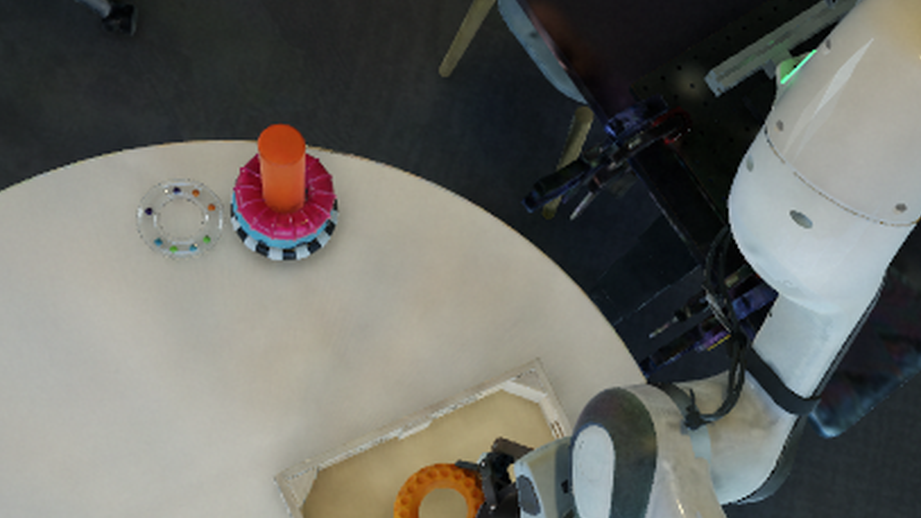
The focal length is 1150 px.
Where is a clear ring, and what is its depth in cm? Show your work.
Location: (186, 186)
Edge pixels: (181, 179), (181, 260)
Apparent span = 260 − 179 = 81 px
Real span ≈ 8.3 cm
Distance from the camera = focal length × real span ÷ apparent span = 1150 × 8.3 ÷ 81 = 117.8 cm
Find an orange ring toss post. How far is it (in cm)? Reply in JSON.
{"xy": [283, 154], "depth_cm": 100.6}
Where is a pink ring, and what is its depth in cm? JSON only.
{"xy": [270, 222], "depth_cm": 110.4}
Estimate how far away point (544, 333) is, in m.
1.235
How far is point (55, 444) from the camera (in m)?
1.086
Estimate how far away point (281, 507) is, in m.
1.126
